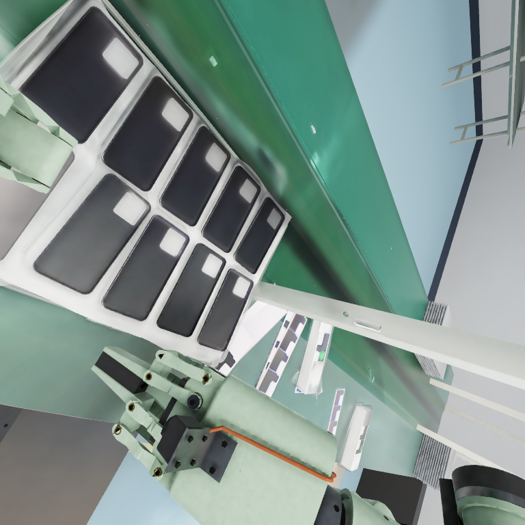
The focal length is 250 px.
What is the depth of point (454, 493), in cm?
21.3
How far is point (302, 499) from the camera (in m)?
0.16
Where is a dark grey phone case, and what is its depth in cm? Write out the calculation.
Pixel: (92, 237)
Edge pixels: (58, 282), (133, 190)
Size in pixels = sqrt((133 - 58)^2 + (282 - 190)^2) = 119 px
Real size: about 17.1 cm
Depth = focal length * real size / size in pixels = 250 * 17.1 / 119 = 35.9 cm
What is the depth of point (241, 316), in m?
0.57
